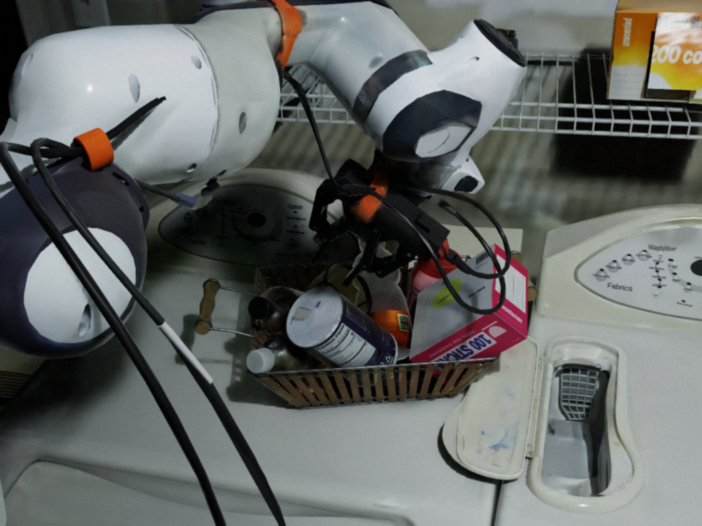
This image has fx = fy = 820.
The depth at the brown wicker basket located at 285,390 is 107.1cm.
Of point 95,108 and the detergent compartment lid located at 500,440, the one in front from the camera's view is point 95,108.
The vector from the detergent compartment lid located at 500,440 to the dark blue can located at 343,343 has a length of 23.4cm.
The distance between the lens and the dark blue can located at 343,343 is 100.7cm.
Point 573,226 has a depth from the camera of 130.9cm.
Subtracting the depth of point 367,170 from that of point 629,380 gives 30.4cm.
Checking point 52,234 against point 251,421, the farther from the camera turns out to be point 251,421.
Seen from the camera, point 692,522 lies at a depth of 92.4cm.
